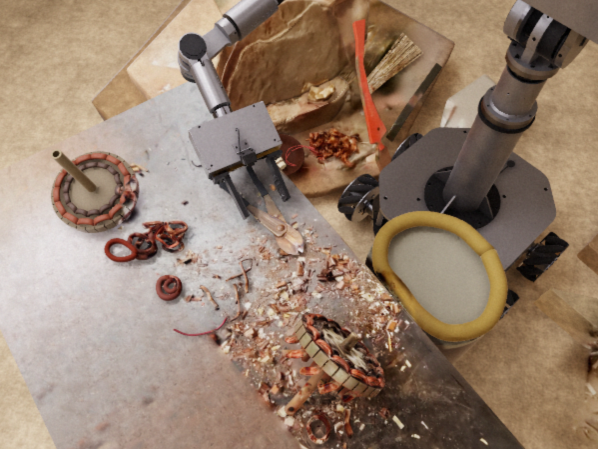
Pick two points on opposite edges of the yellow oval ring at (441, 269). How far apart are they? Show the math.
True span: about 35.9 cm
Edge pixels: (395, 217), (493, 328)
Span in pixels = sqrt((493 - 395)^2 + (328 - 217)^2) = 148 px
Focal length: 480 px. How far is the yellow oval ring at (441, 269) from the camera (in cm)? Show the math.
Distance from the camera = focal length * true span / span in pixels = 480 * 35.9 / 148 = 116.4 cm
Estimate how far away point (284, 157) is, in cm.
187.8
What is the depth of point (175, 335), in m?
0.776
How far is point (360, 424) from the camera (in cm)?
71.7
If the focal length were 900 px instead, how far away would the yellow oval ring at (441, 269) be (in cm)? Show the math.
Distance from the camera = focal length * true span / span in pixels = 900 * 35.9 / 148 = 218.3 cm
